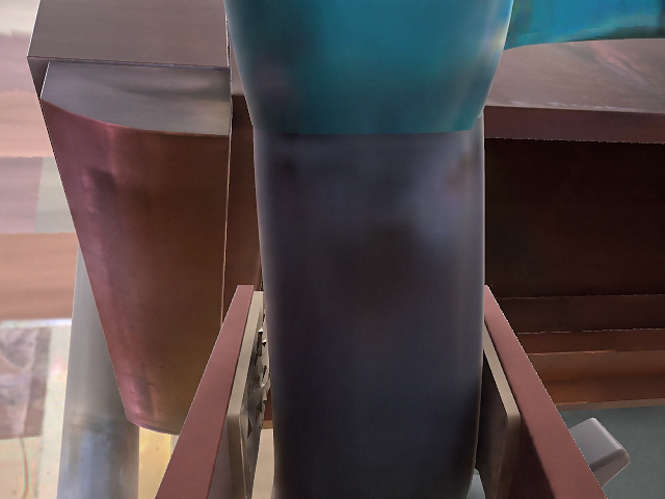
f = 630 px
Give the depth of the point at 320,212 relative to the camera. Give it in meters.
0.090 m
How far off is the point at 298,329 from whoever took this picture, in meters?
0.097 m
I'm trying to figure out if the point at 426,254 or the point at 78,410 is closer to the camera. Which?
the point at 426,254
